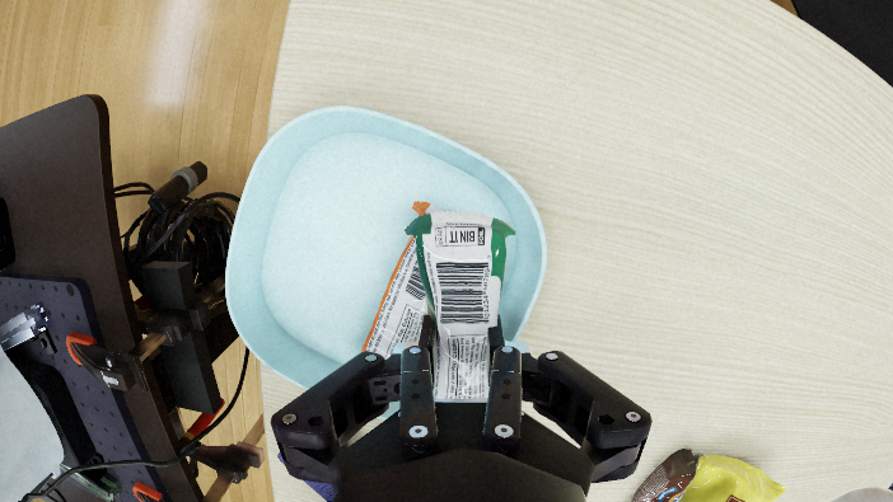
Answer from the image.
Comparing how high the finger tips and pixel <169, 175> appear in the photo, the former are lower.
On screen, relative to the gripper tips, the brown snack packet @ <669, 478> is lower.
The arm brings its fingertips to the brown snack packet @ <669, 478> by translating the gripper 176 millimetres right, 159 millimetres down and 21 millimetres forward.
